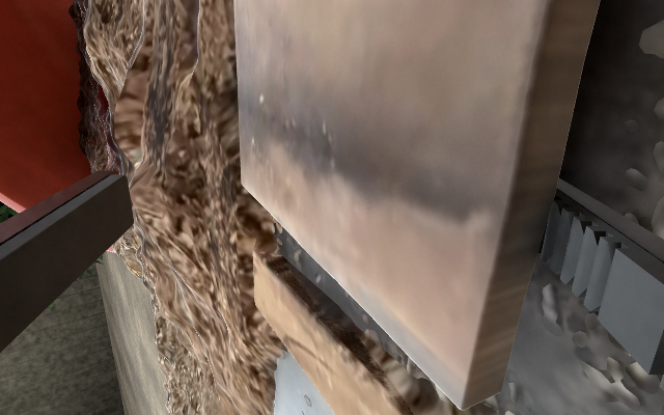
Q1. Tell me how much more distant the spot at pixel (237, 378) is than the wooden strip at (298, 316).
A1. by 0.092 m

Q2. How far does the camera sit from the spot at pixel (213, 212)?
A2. 0.263 m.

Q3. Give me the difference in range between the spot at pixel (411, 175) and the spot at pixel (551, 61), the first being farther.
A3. The spot at pixel (411, 175) sits 0.030 m further back.

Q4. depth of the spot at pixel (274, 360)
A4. It's 0.260 m away.

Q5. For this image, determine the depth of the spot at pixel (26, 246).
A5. Roughly 0.064 m from the viewpoint.

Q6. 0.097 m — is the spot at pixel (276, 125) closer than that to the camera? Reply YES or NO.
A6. NO

